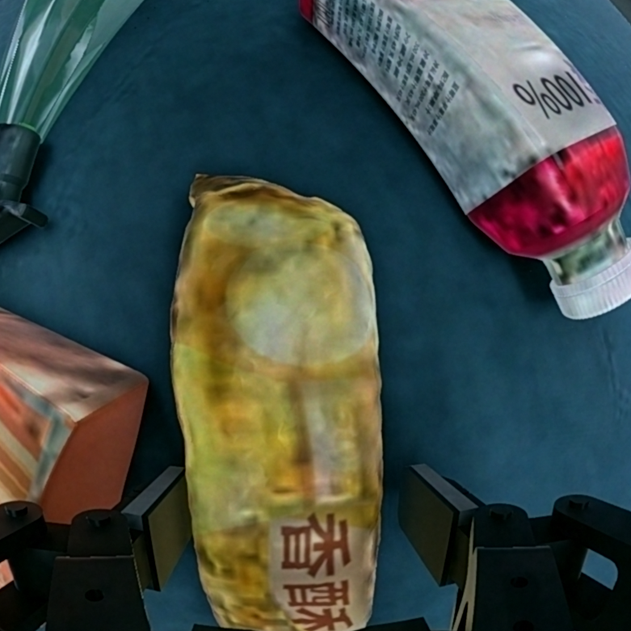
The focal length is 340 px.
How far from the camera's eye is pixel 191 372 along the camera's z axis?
0.08 meters

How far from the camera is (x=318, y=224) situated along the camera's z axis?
86mm

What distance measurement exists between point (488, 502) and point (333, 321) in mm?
106

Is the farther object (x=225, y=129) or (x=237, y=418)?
(x=225, y=129)

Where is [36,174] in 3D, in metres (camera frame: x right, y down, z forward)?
(-0.127, -0.065, 0.111)

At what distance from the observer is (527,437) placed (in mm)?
117

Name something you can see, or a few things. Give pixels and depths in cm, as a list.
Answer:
- yellow gold snack pack (261, 436): 7.6 cm
- red juice bottle (532, 117): 6.8 cm

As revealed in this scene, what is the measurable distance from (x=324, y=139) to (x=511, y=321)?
0.333 ft

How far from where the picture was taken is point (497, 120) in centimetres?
7.5

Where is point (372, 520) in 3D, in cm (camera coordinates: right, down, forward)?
(1.6, 5.4, 7.9)

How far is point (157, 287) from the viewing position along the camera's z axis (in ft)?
0.37

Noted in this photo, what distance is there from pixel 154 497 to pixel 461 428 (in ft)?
0.34

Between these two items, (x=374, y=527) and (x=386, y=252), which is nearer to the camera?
(x=374, y=527)

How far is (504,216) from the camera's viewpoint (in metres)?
0.10

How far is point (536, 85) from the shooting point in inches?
2.71

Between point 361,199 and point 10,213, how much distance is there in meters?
0.14

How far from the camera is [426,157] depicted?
0.408 feet
